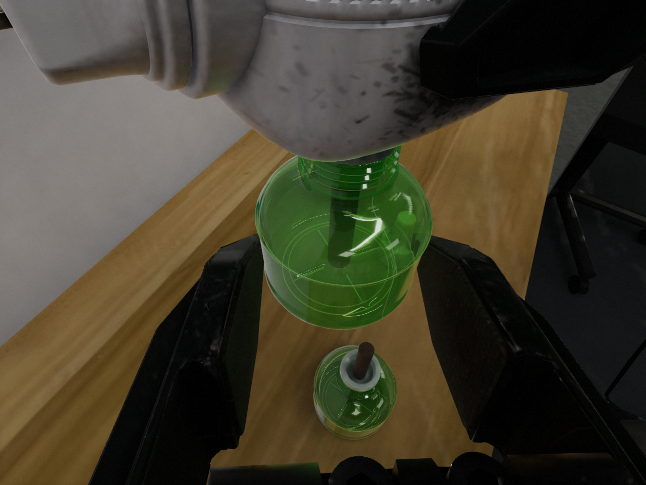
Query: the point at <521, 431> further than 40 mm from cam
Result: yes
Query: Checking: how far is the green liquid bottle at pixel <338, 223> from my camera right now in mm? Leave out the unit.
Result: 78
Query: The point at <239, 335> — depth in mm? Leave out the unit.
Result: 70
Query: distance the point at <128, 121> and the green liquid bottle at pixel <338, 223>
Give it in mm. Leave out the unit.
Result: 245
